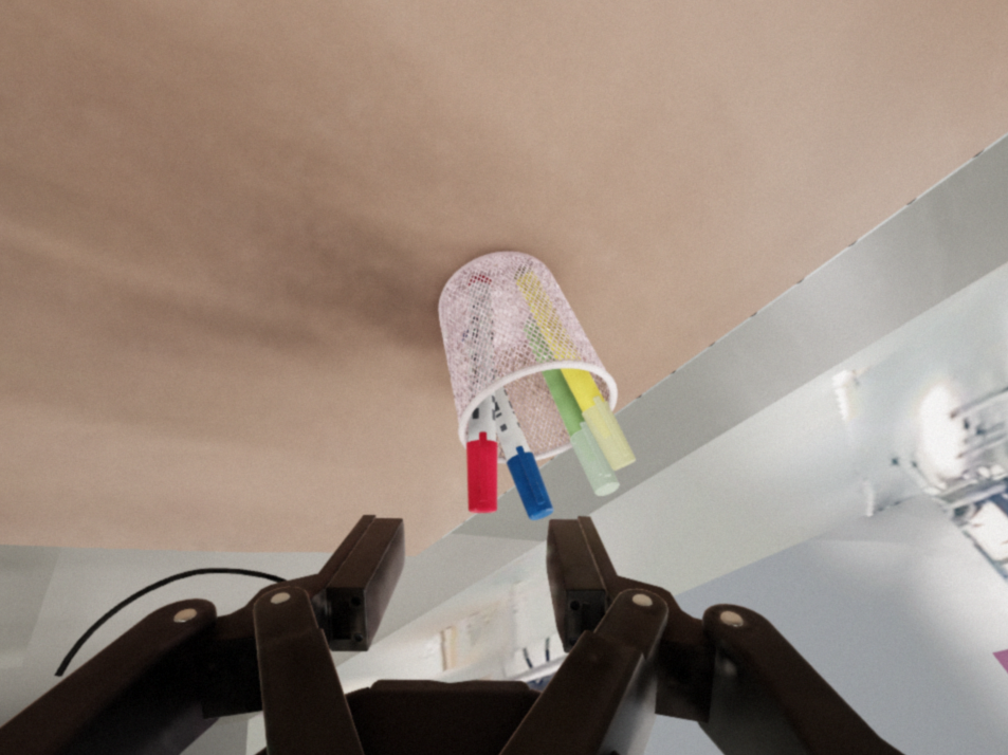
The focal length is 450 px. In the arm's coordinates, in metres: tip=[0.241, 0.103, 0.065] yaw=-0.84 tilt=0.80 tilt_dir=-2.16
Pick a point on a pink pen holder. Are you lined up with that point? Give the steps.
Pink pen holder: at (493, 261)
Where the gripper would land if it went straight down: (420, 273)
Offset right in the picture ~ 0.044 m
Offset up in the picture ~ 0.001 m
Picture right, in the arm's axes = (cos(yaw), sin(yaw)) = (cos(-0.84), sin(-0.84)) = (0.667, -0.745)
Picture up, in the arm's axes = (-sin(yaw), cos(yaw)) = (0.745, 0.667)
Move = offset right * picture right + offset up * picture up = 0.044 * (0.667, -0.745) + 0.001 * (0.745, 0.667) = (0.030, -0.032) m
Goal = tip + move = (0.241, 0.103) + (0.030, -0.032) = (0.271, 0.071) m
Length of the move = sqrt(0.030**2 + (-0.032)**2) = 0.044 m
Lined up (within 0.02 m)? 0.044 >= 0.02, so no
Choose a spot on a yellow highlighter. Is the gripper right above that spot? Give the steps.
Yellow highlighter: at (599, 409)
Where the gripper would land if it went straight down: (420, 273)
Offset right in the picture ~ 0.080 m
Offset up in the picture ~ -0.030 m
Picture right, in the arm's axes = (cos(yaw), sin(yaw)) = (cos(-0.84), sin(-0.84)) = (0.667, -0.745)
Picture up, in the arm's axes = (-sin(yaw), cos(yaw)) = (0.745, 0.667)
Move = offset right * picture right + offset up * picture up = 0.080 * (0.667, -0.745) + (-0.030) * (0.745, 0.667) = (0.031, -0.080) m
Goal = tip + move = (0.241, 0.103) + (0.031, -0.080) = (0.272, 0.023) m
Length of the move = sqrt(0.031**2 + (-0.080)**2) = 0.086 m
Lined up (within 0.02 m)? 0.086 >= 0.02, so no
